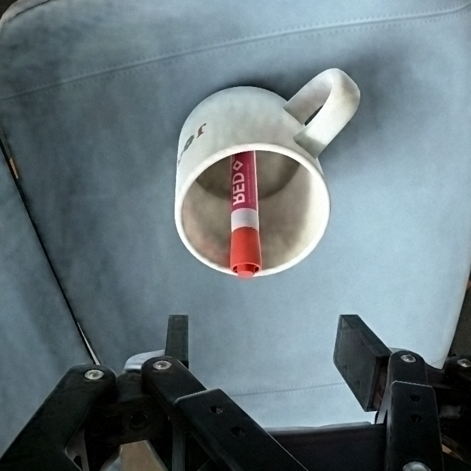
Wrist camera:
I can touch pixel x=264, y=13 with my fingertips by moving 2.1 centimeters to the right, 15.9 centimeters up and 12.5 centimeters forward.
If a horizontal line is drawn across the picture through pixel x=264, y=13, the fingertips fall below it.
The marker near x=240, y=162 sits 14.0 centimeters from the gripper's fingertips.
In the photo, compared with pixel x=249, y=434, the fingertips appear higher.
